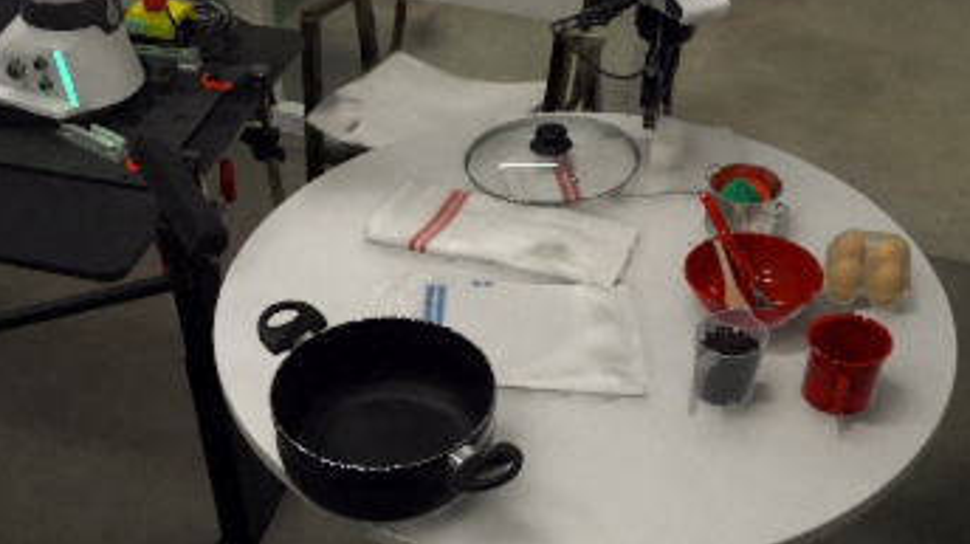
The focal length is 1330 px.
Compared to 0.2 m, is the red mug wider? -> No.
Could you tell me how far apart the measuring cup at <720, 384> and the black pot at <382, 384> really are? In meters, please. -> 0.38 m.
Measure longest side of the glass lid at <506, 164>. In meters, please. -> 0.24 m.
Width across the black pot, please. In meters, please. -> 0.25 m.
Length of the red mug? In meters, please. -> 0.11 m.
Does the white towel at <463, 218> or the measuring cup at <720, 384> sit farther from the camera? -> The white towel.
